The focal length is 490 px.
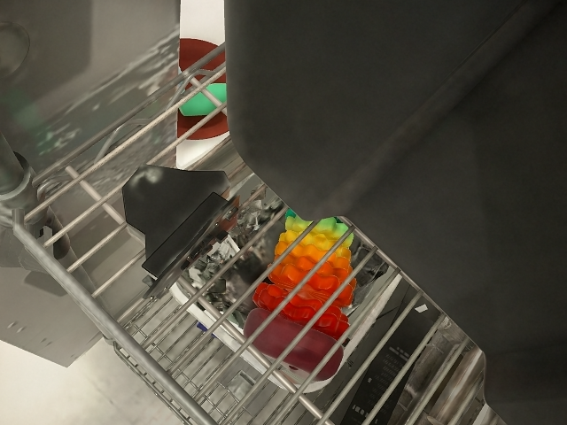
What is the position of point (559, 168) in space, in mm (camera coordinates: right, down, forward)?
(93, -15, 166)

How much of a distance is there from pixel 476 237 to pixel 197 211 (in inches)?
5.37

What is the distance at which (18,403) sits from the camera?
2.885 ft

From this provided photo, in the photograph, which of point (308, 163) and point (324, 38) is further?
point (308, 163)

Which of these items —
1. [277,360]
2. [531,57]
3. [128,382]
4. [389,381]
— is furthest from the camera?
[128,382]

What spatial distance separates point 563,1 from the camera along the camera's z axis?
12.8cm

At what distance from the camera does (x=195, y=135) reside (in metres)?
0.576

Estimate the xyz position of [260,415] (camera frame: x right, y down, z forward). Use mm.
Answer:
(-44, 395, 955)

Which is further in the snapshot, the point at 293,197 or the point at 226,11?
the point at 293,197

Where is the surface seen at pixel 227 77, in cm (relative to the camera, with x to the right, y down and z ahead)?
(-3.1, -7.4, 26.9)

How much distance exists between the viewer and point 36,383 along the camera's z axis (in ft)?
2.942

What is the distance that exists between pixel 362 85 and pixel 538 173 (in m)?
0.069

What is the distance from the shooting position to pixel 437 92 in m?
0.153

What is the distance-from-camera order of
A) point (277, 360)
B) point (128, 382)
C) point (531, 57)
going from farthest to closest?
point (128, 382), point (277, 360), point (531, 57)

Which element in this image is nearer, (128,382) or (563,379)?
(563,379)

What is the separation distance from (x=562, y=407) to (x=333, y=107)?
17.2cm

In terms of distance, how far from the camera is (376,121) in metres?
0.183

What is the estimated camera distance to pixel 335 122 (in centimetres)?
20.4

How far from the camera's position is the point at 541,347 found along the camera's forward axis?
245 millimetres

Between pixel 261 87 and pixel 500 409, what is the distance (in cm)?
22.1

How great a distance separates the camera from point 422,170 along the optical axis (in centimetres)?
22.2

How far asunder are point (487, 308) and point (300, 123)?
140mm

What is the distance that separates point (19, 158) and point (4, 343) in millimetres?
775
